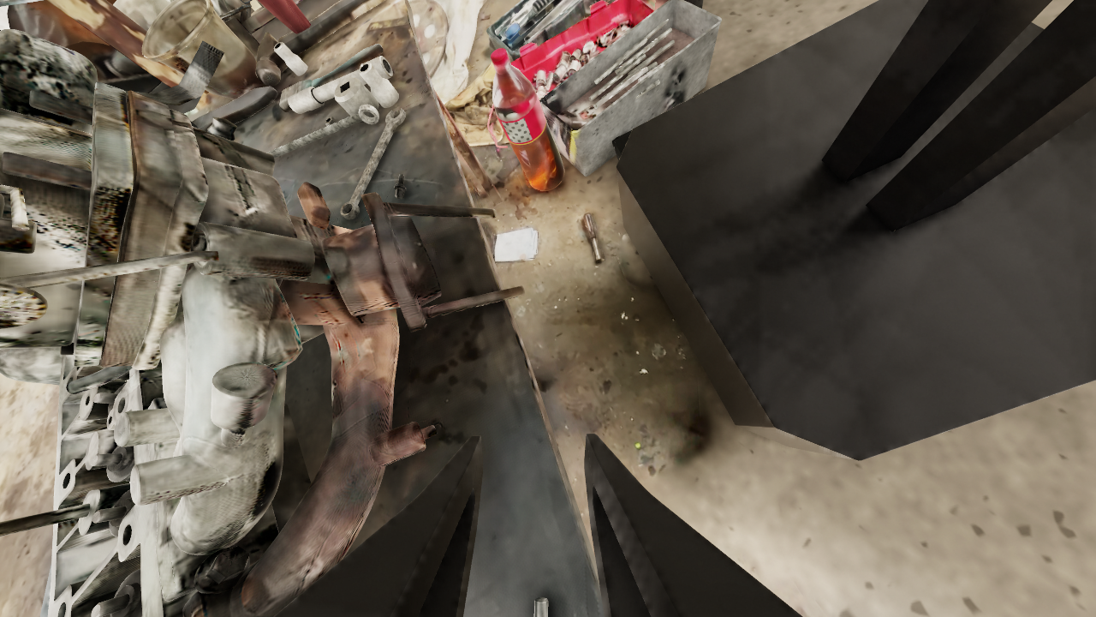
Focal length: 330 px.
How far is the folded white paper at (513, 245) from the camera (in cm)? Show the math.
Physical size ≈ 12.4 cm
Edge pixels: (494, 248), (537, 242)
Size in pixels = √((537 - 494)² + (248 - 242)²) = 43 px
Depth = focal length · physical size / size in pixels = 330 · 12.4 / 43 = 95.2 cm
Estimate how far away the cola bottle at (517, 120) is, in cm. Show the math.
Physical size ≈ 10.0 cm
Edge pixels: (501, 127), (543, 112)
Size in pixels = √((543 - 501)² + (127 - 112)²) = 45 px
Depth = focal length · physical size / size in pixels = 330 · 10.0 / 45 = 73.3 cm
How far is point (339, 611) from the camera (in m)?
0.043
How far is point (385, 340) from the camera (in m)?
0.240
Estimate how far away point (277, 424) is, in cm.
16.2
